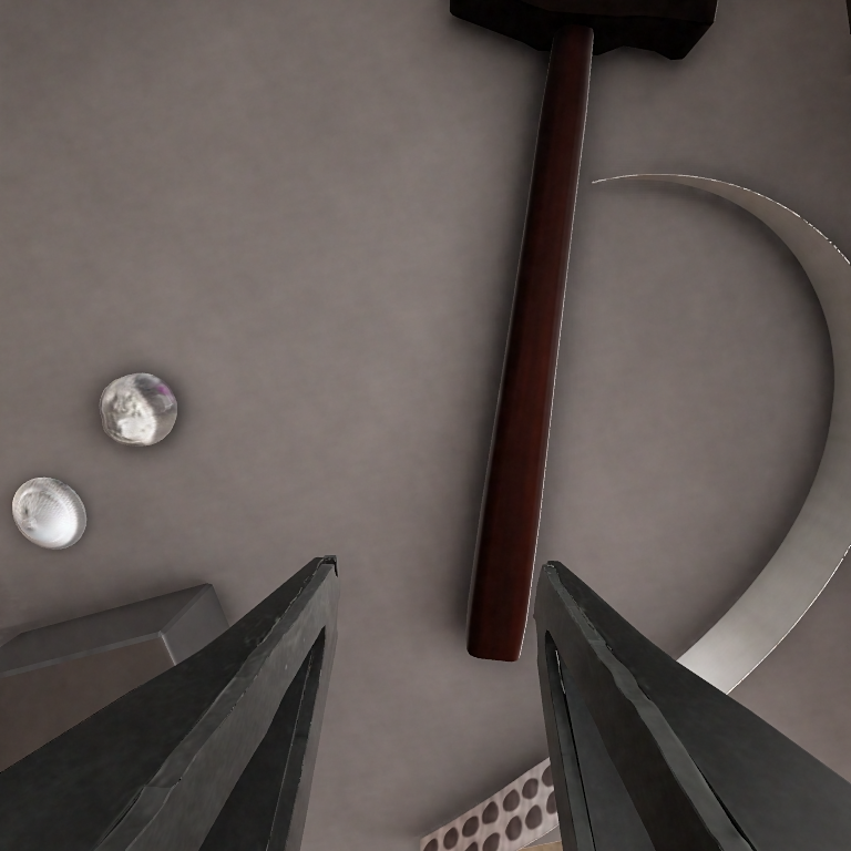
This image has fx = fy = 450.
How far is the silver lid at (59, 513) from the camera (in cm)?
17.6
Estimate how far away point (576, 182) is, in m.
0.14
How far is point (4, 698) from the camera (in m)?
0.16
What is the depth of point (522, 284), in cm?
14.2
